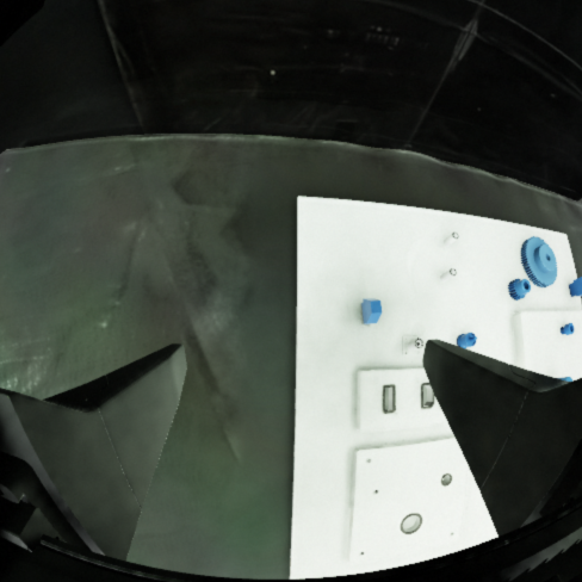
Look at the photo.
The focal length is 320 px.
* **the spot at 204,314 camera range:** 26 centimetres
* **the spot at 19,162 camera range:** 28 centimetres
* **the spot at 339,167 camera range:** 31 centimetres
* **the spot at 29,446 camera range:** 4 centimetres
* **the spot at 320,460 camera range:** 23 centimetres
